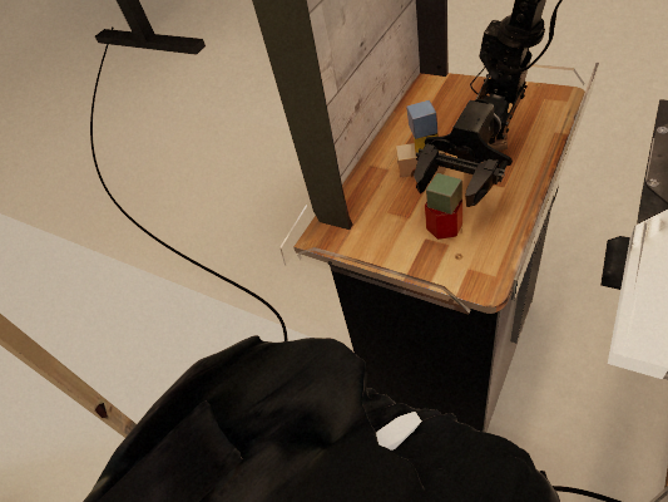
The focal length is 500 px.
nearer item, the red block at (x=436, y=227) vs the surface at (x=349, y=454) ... The surface at (x=349, y=454).
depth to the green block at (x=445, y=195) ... 0.536 m.
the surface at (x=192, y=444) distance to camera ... 0.448 m.
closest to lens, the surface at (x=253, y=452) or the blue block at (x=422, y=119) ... The surface at (x=253, y=452).
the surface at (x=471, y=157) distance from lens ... 0.566 m.
